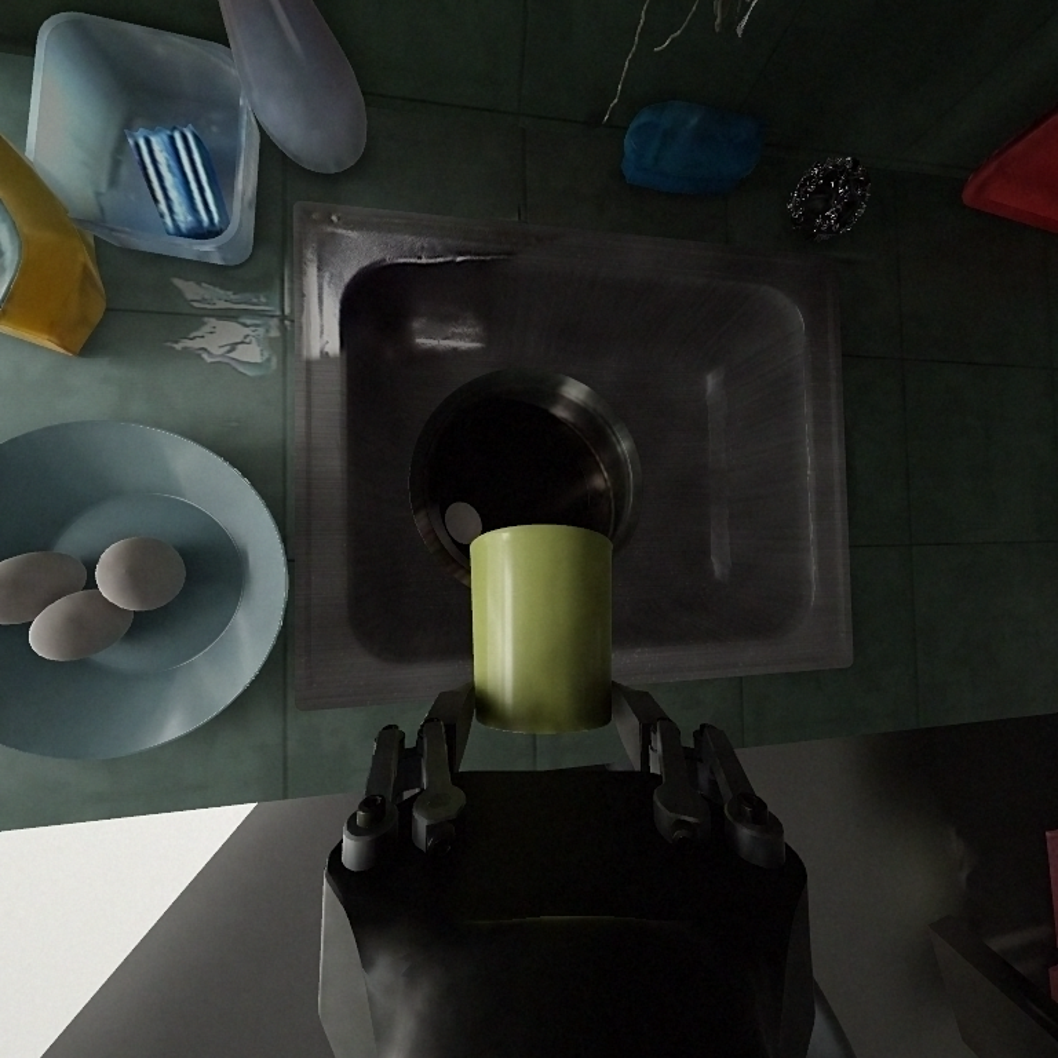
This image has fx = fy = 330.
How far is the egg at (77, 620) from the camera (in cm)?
22.7
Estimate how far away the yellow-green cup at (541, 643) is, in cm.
13.7
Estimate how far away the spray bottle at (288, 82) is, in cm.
24.1
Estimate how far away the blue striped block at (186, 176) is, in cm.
25.2
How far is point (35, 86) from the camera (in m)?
0.230
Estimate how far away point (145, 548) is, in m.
0.231
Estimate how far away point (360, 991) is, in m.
0.051
